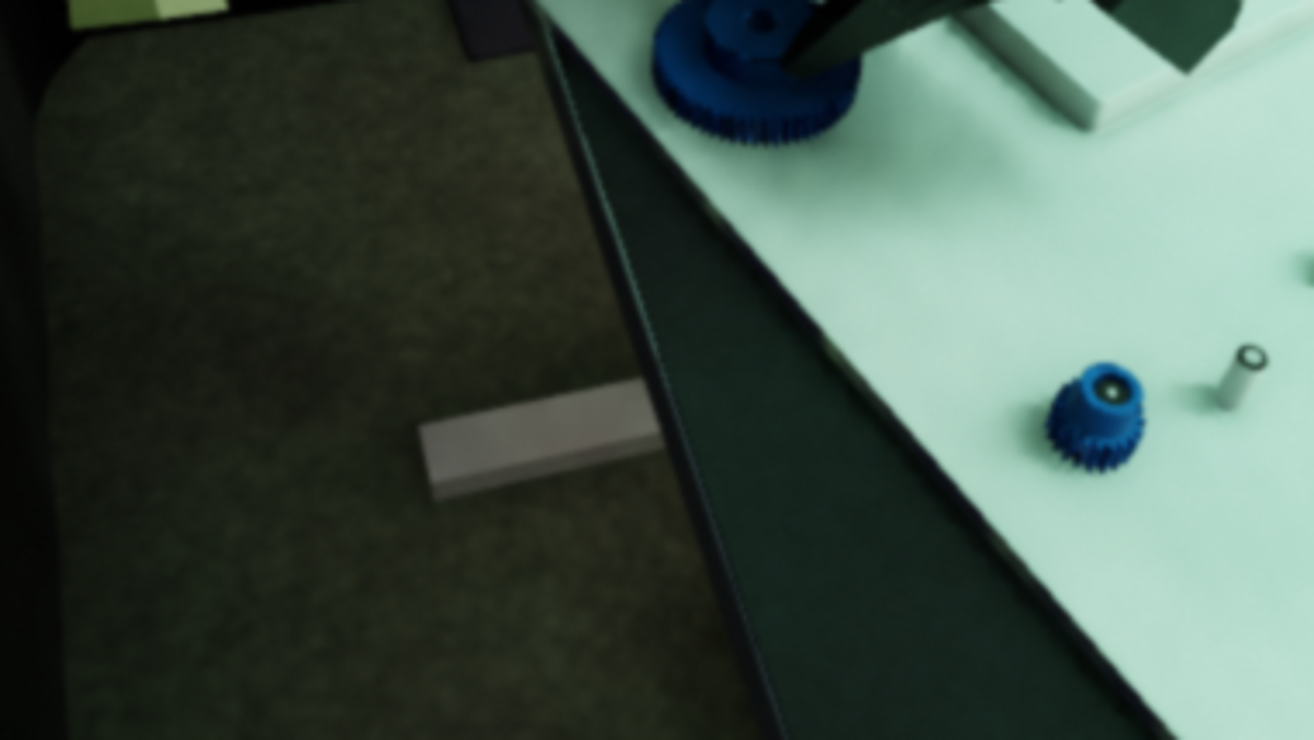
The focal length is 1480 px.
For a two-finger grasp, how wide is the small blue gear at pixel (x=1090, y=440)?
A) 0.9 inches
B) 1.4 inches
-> A
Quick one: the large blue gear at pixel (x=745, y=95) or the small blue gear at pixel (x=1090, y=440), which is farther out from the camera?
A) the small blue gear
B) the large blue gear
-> B
